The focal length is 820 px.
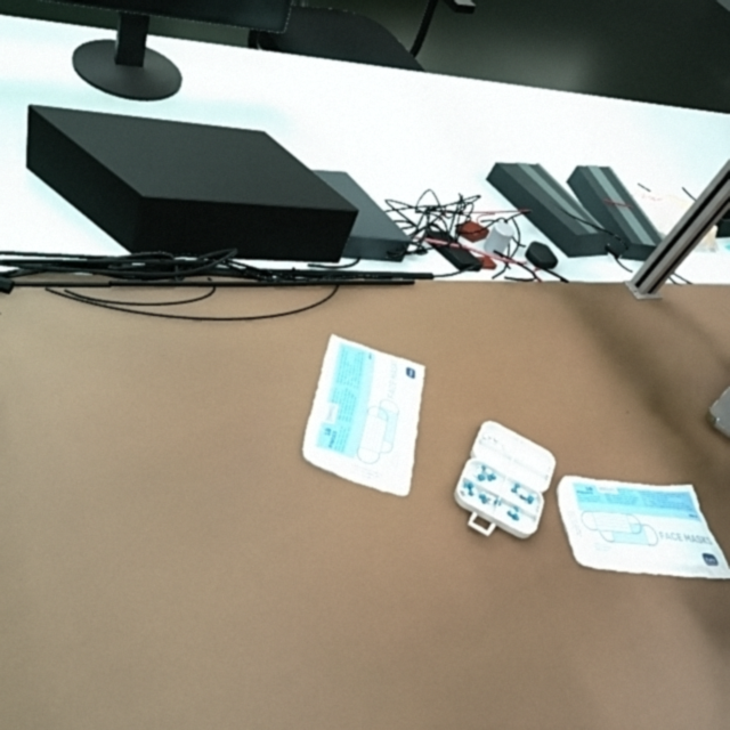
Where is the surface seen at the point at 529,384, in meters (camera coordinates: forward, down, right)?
(1.277, 0.031, 0.258)

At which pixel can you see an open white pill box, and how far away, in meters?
(499, 473), 1.104 meters

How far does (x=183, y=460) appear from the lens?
0.98 m

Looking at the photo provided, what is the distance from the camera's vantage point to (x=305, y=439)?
1.05m

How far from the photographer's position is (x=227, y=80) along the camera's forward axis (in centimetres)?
162.8

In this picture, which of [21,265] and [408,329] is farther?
[408,329]

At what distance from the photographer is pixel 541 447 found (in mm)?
1165

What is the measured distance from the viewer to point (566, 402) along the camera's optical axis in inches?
50.29

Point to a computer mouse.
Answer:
[533,252]

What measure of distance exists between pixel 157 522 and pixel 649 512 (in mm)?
676

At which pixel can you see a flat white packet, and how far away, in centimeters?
(358, 414), 110.0 centimeters

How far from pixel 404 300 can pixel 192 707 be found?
2.384ft

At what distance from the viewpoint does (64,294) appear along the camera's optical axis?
109.1 centimetres

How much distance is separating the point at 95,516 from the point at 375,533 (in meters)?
0.33

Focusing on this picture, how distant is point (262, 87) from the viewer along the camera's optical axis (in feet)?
5.43

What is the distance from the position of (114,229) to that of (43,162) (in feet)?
0.52

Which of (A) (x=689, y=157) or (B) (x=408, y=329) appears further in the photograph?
(A) (x=689, y=157)

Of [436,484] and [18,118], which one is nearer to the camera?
[436,484]

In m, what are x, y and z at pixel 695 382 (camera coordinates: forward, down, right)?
(1.424, 0.031, 0.577)

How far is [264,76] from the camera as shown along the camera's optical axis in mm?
1684
